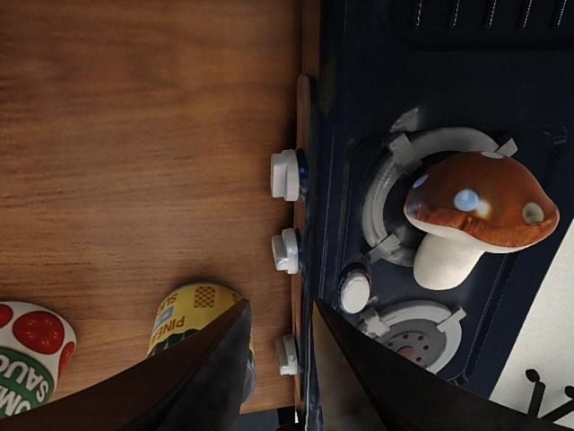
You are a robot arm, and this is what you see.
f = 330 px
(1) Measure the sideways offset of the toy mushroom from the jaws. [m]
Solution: 0.079 meters to the right
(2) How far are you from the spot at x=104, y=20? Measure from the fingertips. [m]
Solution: Roughly 0.150 meters
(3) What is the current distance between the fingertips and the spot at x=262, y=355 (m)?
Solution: Roughly 0.178 meters
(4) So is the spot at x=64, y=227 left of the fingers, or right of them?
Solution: Left
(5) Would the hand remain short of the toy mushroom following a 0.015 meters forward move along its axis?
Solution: Yes
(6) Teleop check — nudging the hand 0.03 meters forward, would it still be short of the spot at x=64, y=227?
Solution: Yes
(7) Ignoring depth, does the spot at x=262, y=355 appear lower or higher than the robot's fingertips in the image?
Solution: Lower
